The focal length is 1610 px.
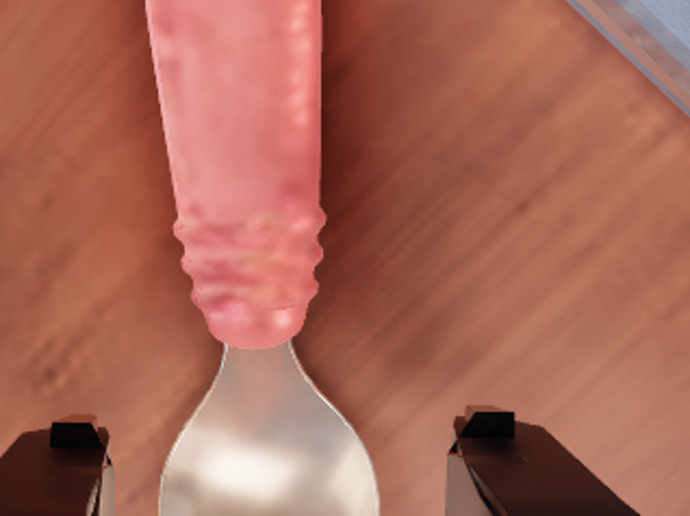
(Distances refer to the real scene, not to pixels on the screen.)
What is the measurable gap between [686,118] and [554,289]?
0.095 ft

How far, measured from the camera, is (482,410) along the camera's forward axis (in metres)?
0.20

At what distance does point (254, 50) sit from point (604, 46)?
5.0 centimetres

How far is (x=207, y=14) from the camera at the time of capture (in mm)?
195

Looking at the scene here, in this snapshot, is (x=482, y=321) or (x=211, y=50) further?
(x=482, y=321)

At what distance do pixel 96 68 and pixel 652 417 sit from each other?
9.3cm

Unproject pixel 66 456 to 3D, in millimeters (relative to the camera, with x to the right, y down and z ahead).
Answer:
(-33, 24, 189)

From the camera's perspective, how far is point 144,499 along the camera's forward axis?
0.756 feet

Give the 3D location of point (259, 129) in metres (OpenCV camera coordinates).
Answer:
(-0.011, -0.016, 0.200)

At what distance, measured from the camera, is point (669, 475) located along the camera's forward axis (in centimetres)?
23.7

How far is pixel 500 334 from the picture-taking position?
228mm

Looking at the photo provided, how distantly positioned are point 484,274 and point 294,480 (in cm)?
4.0

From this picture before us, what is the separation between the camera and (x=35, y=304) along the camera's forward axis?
22.1 cm

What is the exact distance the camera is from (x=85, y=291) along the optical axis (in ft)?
0.72

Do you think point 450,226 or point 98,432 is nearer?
point 98,432

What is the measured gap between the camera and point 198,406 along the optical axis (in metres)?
0.22
